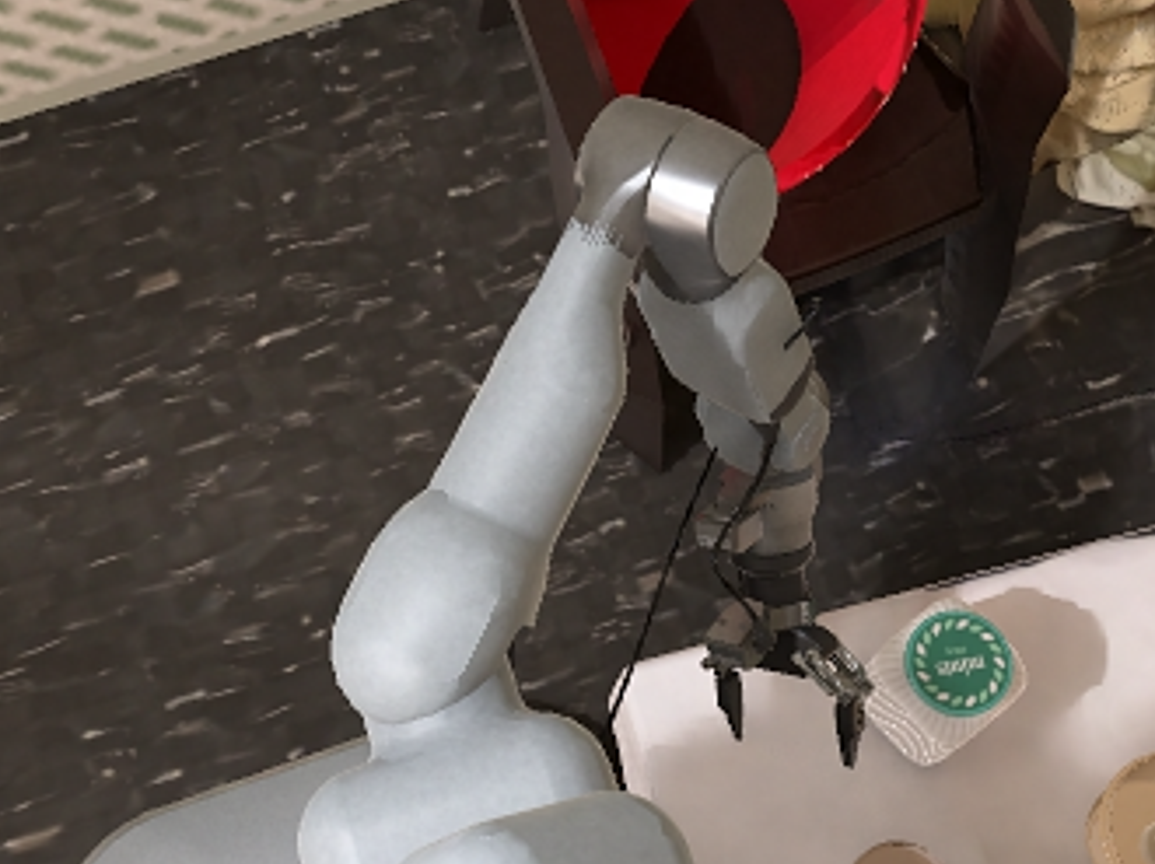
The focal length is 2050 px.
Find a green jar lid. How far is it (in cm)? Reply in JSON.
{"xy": [978, 666], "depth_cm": 171.0}
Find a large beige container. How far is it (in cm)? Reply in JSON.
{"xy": [1142, 781], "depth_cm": 184.8}
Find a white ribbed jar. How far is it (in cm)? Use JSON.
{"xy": [894, 701], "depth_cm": 177.0}
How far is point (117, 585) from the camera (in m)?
2.501
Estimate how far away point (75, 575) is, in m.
2.512
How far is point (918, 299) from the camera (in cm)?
250.1
